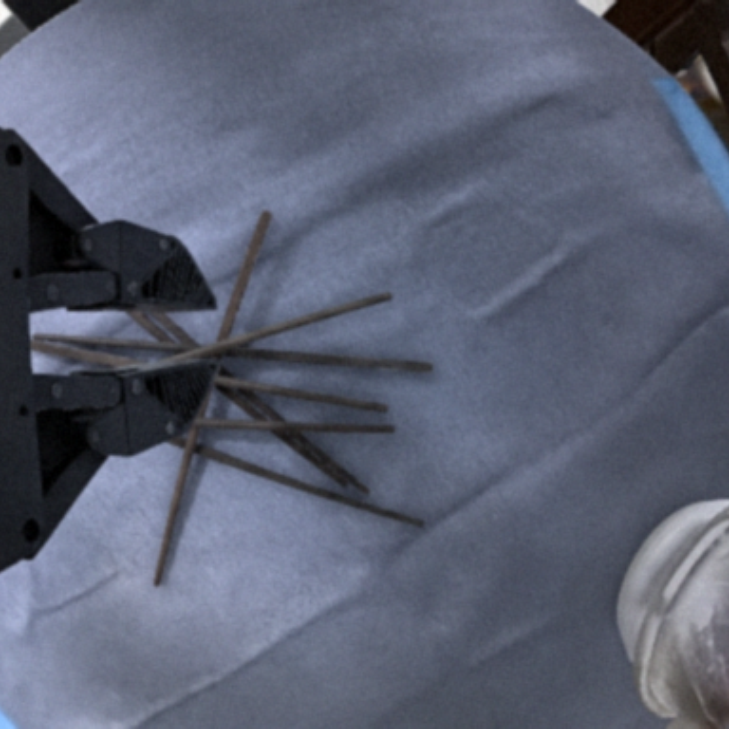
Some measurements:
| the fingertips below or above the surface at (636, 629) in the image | Above. |
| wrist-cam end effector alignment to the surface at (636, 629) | Right by 10.0in, down by 7.6in. |
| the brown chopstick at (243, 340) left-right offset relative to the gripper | Right by 0.1in. |
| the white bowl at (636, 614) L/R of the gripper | Right. |
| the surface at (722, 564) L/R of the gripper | Right. |
